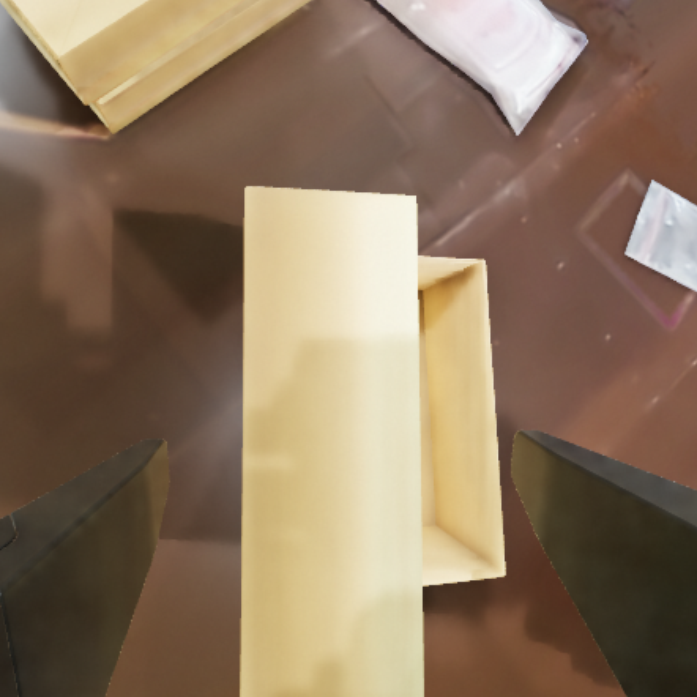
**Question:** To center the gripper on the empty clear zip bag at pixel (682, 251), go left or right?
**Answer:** right

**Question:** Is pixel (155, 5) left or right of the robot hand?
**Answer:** left

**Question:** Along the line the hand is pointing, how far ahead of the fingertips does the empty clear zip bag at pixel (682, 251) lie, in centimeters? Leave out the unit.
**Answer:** 20.1

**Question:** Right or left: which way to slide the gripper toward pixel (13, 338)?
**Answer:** left

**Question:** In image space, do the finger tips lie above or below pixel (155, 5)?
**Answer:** below

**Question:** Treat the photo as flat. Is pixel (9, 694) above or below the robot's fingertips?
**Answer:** below

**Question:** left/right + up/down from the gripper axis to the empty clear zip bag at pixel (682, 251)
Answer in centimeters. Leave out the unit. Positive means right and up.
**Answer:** [21.6, 1.2]

